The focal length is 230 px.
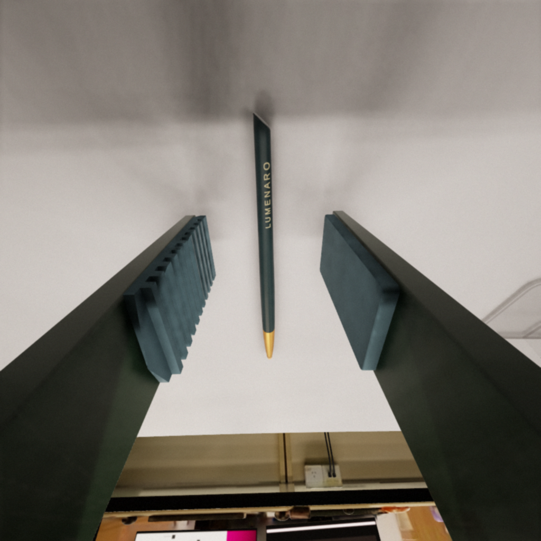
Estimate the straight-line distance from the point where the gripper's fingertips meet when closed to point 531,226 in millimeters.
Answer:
115

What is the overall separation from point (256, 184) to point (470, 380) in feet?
0.239

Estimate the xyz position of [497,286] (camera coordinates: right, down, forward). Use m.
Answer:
(0.124, 0.009, 0.125)

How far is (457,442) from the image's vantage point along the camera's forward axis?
0.094ft

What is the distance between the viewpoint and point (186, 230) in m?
0.066

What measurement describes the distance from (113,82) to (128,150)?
0.017 meters

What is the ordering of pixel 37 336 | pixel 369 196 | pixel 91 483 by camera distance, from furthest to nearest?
pixel 37 336, pixel 369 196, pixel 91 483

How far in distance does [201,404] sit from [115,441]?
0.253m

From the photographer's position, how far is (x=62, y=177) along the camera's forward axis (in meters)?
0.080

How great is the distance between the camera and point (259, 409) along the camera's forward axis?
26.9 centimetres

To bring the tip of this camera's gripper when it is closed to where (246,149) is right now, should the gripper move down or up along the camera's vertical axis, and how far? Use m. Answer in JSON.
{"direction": "up", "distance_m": 0.030}

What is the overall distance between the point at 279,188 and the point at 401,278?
0.057 meters

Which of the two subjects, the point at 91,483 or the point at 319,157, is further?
the point at 319,157

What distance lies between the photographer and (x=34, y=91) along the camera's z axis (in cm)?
6.3

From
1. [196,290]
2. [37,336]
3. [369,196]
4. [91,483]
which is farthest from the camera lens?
[37,336]

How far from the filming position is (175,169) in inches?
3.09

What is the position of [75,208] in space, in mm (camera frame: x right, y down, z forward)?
(-75, -24, 88)

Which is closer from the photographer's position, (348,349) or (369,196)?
(369,196)

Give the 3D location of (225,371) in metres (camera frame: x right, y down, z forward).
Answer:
(-0.038, 0.085, 0.194)

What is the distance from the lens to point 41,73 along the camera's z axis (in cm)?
6.1

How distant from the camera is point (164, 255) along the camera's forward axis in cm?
5.2

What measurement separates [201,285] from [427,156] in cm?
8.6

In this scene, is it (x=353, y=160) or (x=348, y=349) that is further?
(x=348, y=349)

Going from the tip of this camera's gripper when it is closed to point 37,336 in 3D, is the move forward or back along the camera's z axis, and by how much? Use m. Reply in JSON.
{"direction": "forward", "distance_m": 0.064}

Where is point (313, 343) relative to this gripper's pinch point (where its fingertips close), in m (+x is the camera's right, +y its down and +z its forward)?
(0.032, 0.061, 0.079)

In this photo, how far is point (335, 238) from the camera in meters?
0.067
